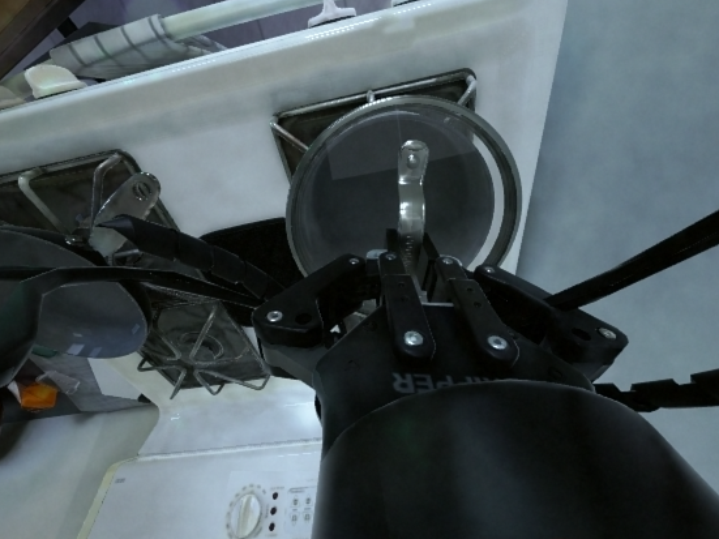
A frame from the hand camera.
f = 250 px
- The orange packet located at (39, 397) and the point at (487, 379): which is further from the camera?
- the orange packet located at (39, 397)
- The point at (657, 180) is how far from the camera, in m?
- 0.203 meters
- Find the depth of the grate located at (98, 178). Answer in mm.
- 282 millimeters
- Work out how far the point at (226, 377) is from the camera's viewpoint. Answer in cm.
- 47.3 centimeters
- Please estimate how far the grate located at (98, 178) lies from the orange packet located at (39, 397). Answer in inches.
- 38.4 inches
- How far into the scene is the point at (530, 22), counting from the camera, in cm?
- 23.5 centimeters
